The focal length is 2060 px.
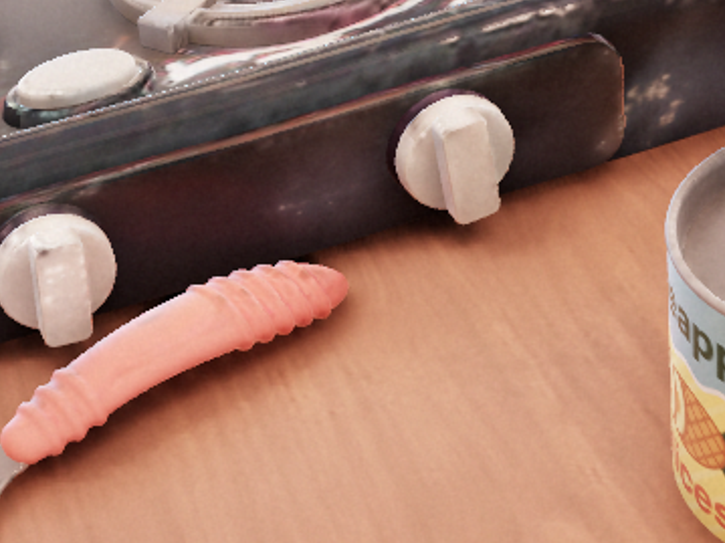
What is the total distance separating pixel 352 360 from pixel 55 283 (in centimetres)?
6.4

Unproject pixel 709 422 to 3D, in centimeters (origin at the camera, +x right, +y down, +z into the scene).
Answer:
(6.1, 2.7, 36.4)

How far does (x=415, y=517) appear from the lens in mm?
393

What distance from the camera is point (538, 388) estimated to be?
41.8 centimetres

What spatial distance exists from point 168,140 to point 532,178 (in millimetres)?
86

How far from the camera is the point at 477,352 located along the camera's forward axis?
429 mm

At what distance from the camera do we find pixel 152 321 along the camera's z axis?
1.383ft

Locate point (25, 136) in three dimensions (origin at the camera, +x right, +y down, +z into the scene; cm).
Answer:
(-7.1, -2.9, 43.1)

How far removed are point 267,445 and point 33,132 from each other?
0.084 metres

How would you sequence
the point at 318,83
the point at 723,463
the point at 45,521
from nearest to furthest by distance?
the point at 723,463, the point at 45,521, the point at 318,83

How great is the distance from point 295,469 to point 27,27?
0.440ft

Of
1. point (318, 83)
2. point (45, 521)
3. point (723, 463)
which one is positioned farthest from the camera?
point (318, 83)

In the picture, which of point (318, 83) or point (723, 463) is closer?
point (723, 463)

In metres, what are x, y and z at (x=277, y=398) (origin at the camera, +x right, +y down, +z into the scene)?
(-0.018, 0.026, 0.425)

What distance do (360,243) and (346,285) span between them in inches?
0.87

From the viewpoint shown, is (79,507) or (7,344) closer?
(79,507)

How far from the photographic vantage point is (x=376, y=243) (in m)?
0.463

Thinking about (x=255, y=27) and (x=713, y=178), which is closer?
(x=713, y=178)

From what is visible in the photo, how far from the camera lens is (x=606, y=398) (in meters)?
0.414

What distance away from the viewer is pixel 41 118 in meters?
0.438

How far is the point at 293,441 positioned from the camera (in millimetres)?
414

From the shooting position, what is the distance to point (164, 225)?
439mm

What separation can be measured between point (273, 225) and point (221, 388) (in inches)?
1.61
